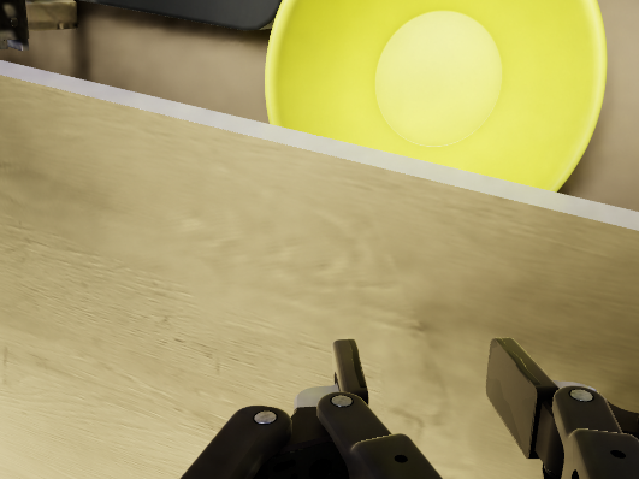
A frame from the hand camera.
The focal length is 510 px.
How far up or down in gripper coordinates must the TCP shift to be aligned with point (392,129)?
up: 7.1 cm
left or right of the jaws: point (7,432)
left
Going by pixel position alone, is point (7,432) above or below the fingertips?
below
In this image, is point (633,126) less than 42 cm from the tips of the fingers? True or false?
true
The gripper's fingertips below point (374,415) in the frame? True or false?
false
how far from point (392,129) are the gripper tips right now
approximately 22.1 cm
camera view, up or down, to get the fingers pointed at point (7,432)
down
